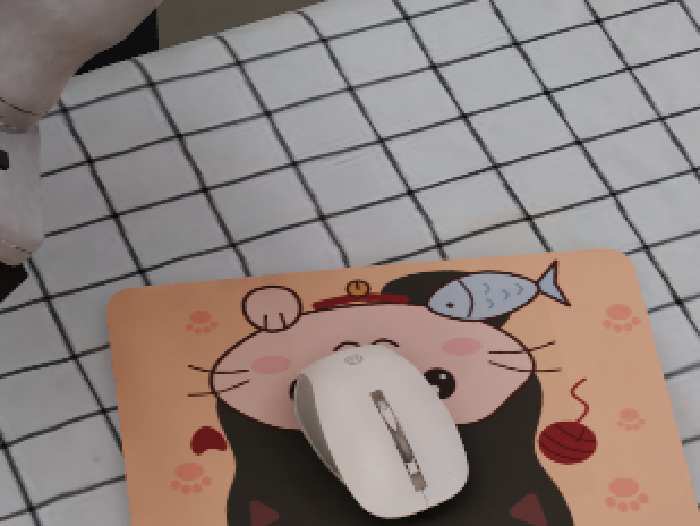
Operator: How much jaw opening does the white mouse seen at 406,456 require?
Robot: That'd be about 0.06 m.
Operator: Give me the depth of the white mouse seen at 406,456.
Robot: 1.27 m, roughly.
